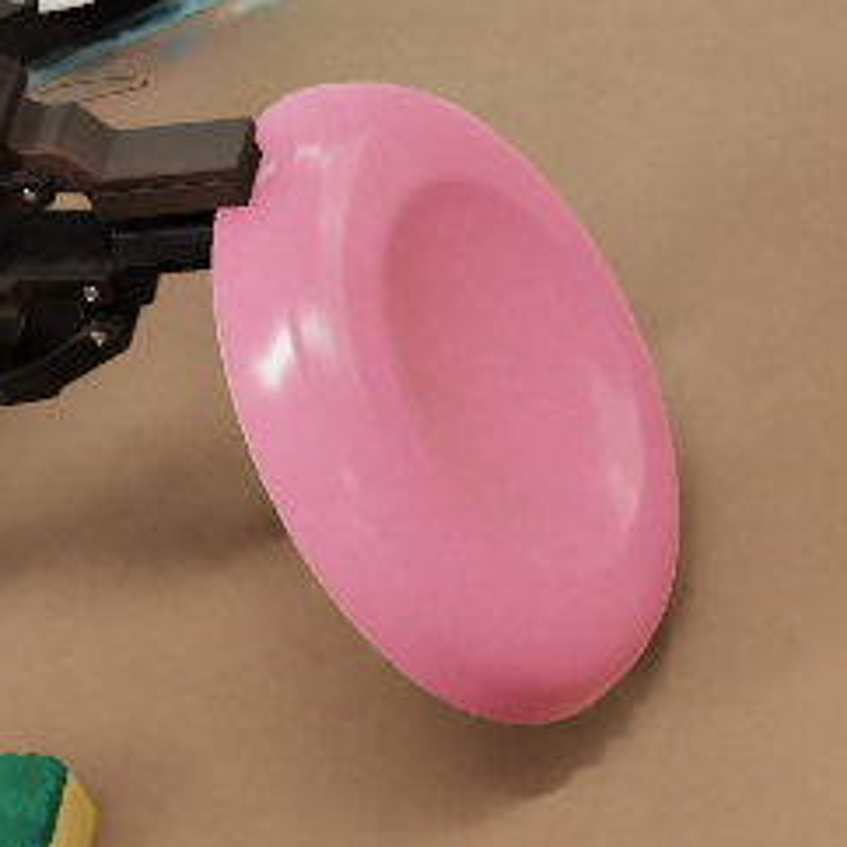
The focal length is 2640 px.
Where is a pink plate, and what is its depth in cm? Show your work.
Pixel: (365, 411)
Opposite edges: (309, 87), (584, 706)
Size in pixels = sqrt((584 - 309)^2 + (706 - 87)^2) = 677 px
Real size ≈ 19.2 cm
Depth = focal length * real size / size in pixels = 2640 * 19.2 / 677 = 74.9 cm
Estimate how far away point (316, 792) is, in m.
0.826
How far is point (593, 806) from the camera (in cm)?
80.1
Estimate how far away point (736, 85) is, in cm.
97.9
